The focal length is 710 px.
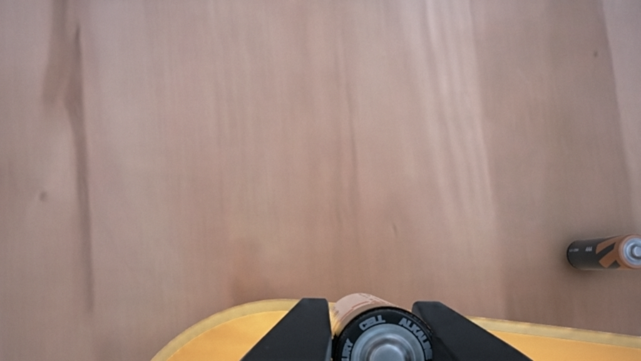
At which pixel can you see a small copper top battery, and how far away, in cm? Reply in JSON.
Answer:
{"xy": [616, 247], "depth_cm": 20.4}

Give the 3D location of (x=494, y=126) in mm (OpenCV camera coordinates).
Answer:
(62, -19, 250)

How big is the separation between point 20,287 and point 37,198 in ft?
0.100

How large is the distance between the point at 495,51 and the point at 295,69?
72 mm

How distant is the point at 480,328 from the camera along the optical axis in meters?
0.095

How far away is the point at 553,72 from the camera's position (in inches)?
9.95

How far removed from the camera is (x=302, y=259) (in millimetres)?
244

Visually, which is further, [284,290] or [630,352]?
[284,290]

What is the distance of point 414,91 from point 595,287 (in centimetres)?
9.2

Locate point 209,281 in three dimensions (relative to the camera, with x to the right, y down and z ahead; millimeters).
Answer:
(-38, 34, 242)

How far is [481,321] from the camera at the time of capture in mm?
161

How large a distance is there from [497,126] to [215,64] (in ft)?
0.336

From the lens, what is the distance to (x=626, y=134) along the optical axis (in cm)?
25.0

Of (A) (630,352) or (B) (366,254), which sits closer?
(A) (630,352)

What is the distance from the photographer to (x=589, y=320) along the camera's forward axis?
24.2 cm

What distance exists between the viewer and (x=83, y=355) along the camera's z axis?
0.239 metres

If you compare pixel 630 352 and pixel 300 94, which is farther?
pixel 300 94

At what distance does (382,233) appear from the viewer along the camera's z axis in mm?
245
